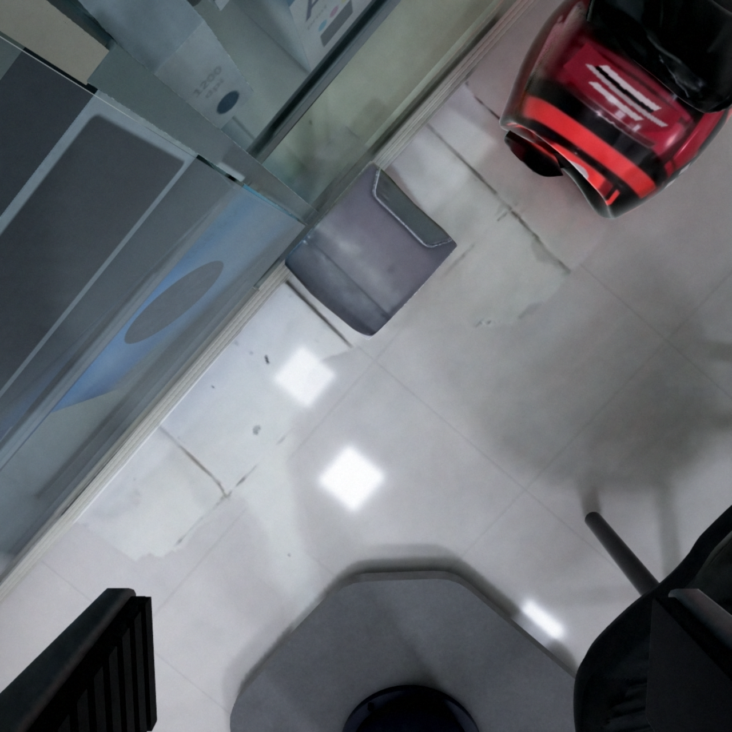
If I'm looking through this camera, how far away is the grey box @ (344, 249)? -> 709 millimeters.
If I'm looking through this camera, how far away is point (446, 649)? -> 877 millimeters.
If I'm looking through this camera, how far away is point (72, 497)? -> 809 millimeters.
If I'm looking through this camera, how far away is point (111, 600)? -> 87 millimeters.
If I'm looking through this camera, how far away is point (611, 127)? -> 598 millimeters.
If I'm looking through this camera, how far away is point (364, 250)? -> 707 millimeters.
